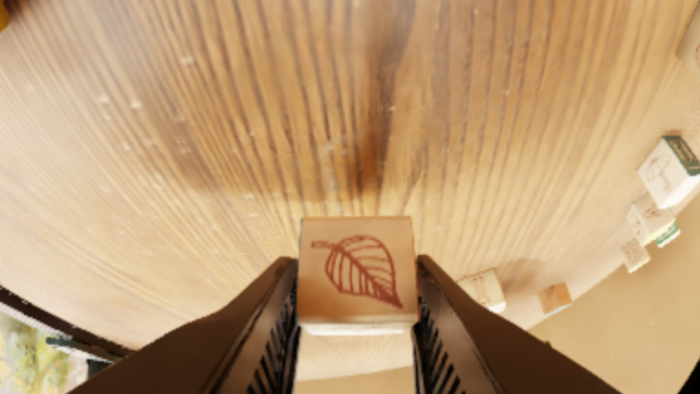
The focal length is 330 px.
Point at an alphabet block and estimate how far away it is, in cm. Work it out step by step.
Position in the image: (356, 297)
Edges: (296, 276), (417, 274)
Apparent size = sqrt((417 - 296)^2 + (276 - 274)^2) = 121 px
Physical size ≈ 3.0 cm
Distance from the camera = focal length * physical size / apparent size = 330 * 3.0 / 121 = 8.2 cm
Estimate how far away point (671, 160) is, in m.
0.117
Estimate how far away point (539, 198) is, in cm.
15.1
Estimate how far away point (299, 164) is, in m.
0.109
